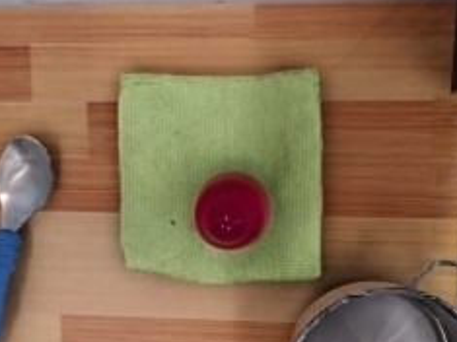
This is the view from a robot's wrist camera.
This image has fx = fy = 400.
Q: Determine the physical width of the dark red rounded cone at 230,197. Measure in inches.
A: 1.5 inches.
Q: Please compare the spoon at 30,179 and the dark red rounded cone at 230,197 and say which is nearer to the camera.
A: The dark red rounded cone.
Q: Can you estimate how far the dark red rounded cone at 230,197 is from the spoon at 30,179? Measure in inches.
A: 4.8 inches.
